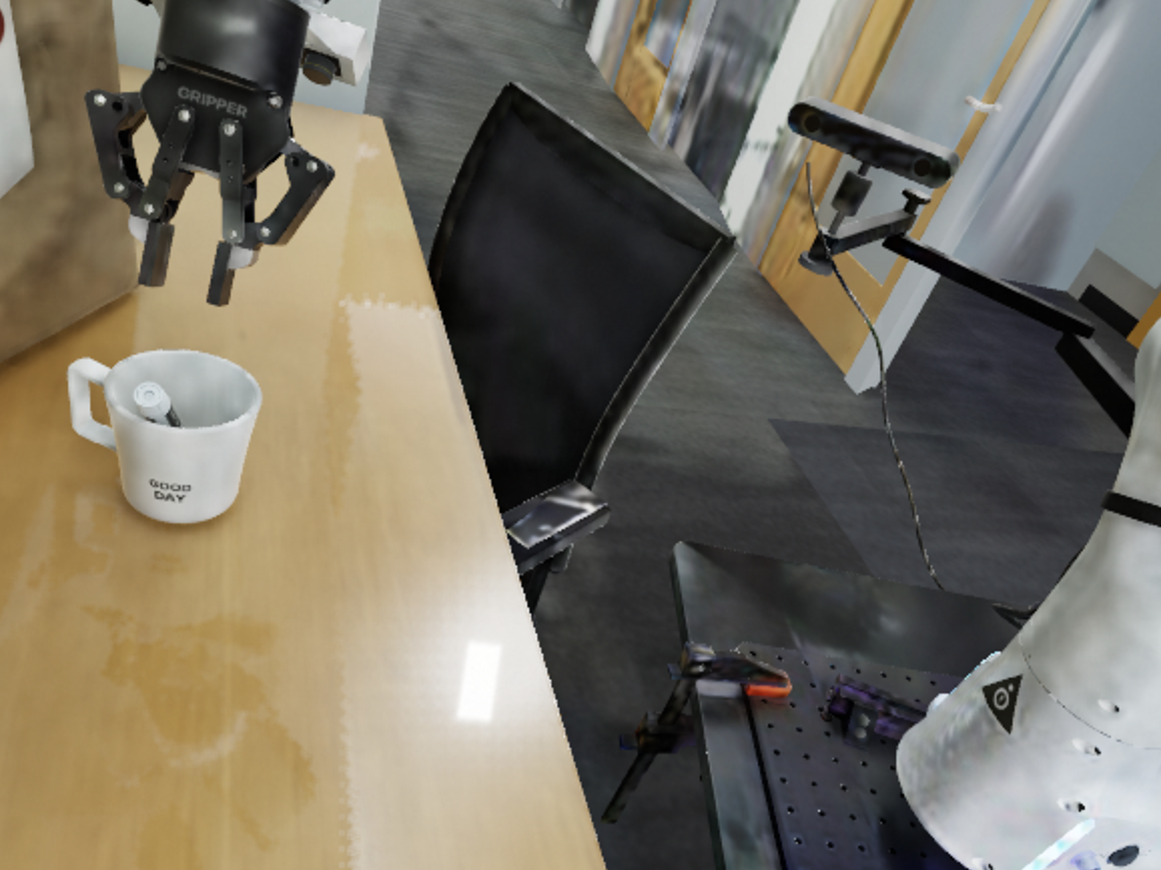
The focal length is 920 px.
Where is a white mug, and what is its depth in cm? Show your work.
Location: (155, 482)
Edges: (161, 351), (177, 522)
Size in pixels = √((177 - 161)² + (522 - 351)²) = 172 px
Actual size ≈ 11.8 cm
Distance from the camera = focal length × actual size / size in pixels = 920 × 11.8 / 172 = 63.1 cm
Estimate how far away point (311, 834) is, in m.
0.495
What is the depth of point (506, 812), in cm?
54.1
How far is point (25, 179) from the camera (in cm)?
66.9
